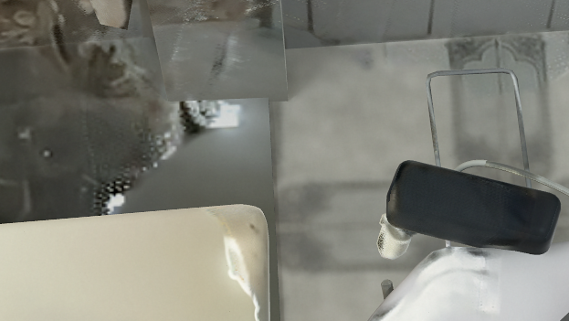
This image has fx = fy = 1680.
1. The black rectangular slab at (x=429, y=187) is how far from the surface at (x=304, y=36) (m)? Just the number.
1.17
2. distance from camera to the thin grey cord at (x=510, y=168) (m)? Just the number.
1.21
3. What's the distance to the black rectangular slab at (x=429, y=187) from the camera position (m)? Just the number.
1.21
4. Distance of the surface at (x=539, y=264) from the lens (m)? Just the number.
1.21
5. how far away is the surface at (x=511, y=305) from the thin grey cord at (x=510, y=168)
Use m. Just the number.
0.10
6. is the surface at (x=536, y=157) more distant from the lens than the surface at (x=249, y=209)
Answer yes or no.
Yes
